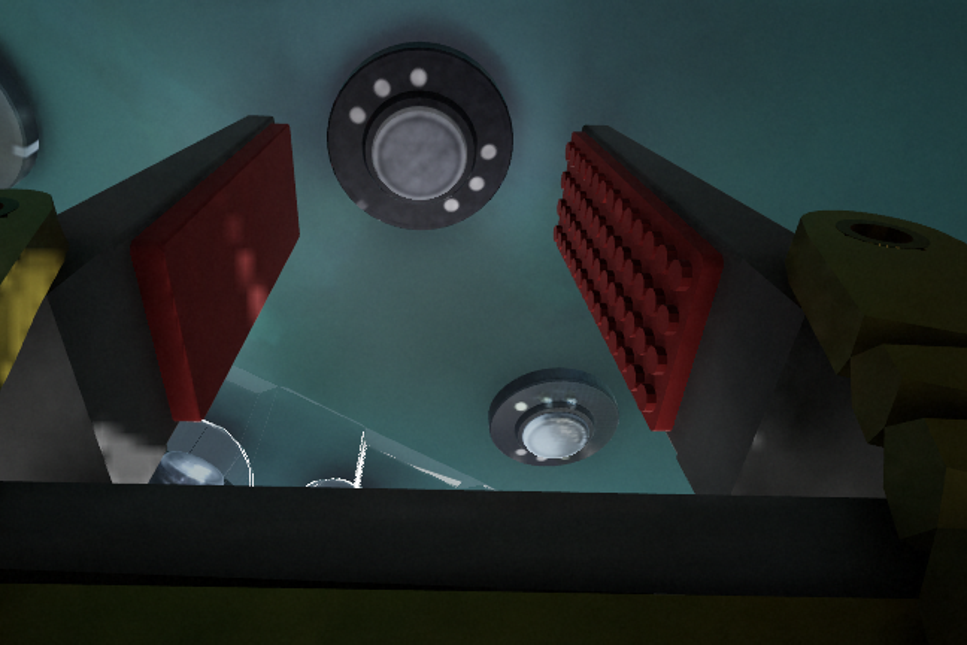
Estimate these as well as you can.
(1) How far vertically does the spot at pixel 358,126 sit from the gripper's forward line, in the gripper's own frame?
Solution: Up: 0.4 in
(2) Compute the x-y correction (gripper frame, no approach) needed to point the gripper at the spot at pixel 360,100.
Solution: Left: 0.5 in / up: 0.6 in
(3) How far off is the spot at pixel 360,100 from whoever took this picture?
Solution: 4.1 in
